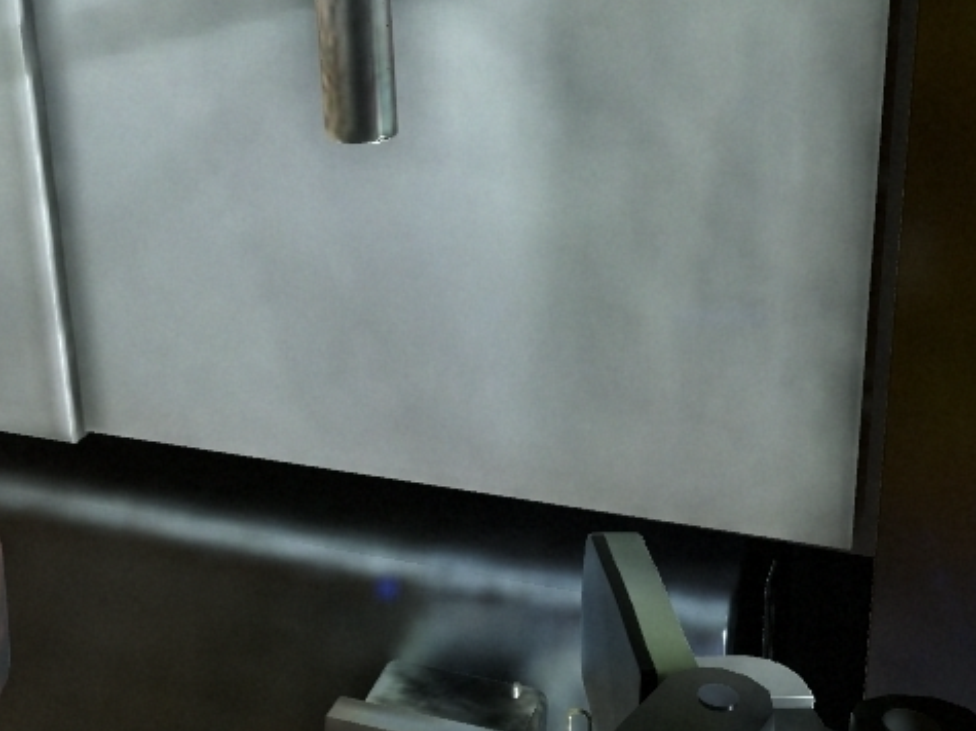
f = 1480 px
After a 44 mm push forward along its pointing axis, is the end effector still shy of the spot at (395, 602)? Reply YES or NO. YES
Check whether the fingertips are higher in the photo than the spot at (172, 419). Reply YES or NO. NO.
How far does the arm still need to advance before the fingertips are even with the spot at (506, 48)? Around 69 mm forward.
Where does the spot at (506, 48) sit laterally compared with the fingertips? 34 mm right, more or less.
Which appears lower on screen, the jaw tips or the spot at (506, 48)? The jaw tips are lower in the picture.
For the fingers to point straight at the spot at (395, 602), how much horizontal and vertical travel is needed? Shift 16 mm right and 52 mm down.
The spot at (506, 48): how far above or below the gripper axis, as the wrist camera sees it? Estimate: 64 mm up.
